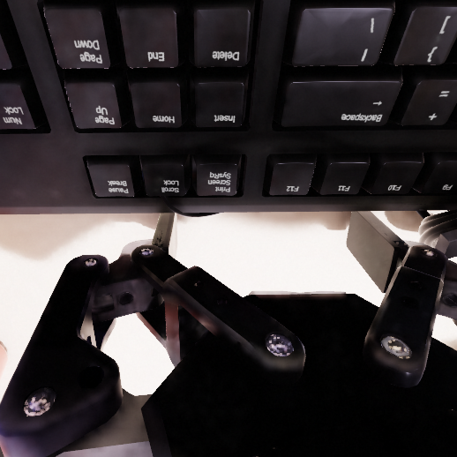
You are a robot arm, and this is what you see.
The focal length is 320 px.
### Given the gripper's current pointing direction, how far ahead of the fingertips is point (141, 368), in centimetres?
The forward distance from the fingertips along the approach axis to point (141, 368) is 6 centimetres.

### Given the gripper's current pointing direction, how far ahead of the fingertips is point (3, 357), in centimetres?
The forward distance from the fingertips along the approach axis to point (3, 357) is 3 centimetres.

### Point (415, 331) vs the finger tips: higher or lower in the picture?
In the picture, point (415, 331) appears lower than the finger tips.

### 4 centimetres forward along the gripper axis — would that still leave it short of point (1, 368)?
No.

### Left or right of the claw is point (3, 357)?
To grasp point (3, 357), the jaws have to slide left.

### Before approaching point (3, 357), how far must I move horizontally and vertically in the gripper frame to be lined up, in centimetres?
Aligning the claw with point (3, 357) in the tool frame takes 19 centimetres left and 14 centimetres down.

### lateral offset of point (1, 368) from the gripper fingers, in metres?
Measured left/right from the fingertips, point (1, 368) sits 0.19 metres left.

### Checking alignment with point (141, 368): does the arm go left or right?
In the photo, point (141, 368) is found to the left of the gripper.

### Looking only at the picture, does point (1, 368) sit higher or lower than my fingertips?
In the picture, point (1, 368) appears lower than the fingertips.

